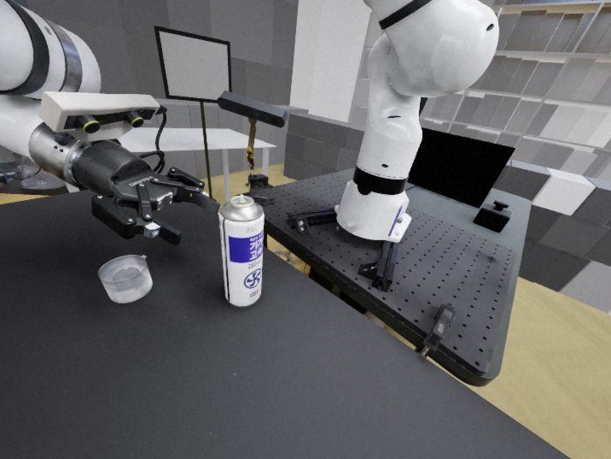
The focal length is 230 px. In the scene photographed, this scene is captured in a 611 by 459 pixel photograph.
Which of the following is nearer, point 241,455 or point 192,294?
point 241,455

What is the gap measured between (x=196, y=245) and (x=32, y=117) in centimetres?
29.3

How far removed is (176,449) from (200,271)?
0.258 m

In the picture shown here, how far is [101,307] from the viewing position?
33.9 centimetres

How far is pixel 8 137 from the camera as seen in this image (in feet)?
0.924

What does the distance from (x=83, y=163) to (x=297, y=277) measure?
0.361 meters

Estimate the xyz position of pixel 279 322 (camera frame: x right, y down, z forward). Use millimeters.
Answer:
(-42, 148, 359)

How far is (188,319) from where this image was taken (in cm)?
34.3

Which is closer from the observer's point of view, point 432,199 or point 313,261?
point 313,261

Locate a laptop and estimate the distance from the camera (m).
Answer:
[438, 163], 0.924 m

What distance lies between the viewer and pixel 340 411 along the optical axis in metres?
0.270

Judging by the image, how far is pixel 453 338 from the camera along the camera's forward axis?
359 mm

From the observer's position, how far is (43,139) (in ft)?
0.904

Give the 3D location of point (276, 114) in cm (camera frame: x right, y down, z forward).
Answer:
(-7.1, -27.2, 53.8)

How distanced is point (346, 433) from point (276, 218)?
443 millimetres

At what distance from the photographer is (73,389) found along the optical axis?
252mm

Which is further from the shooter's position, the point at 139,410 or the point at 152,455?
the point at 139,410

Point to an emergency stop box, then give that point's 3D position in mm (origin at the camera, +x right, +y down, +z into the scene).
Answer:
(490, 215), at (592, -44, 734)

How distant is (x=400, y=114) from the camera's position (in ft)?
1.406
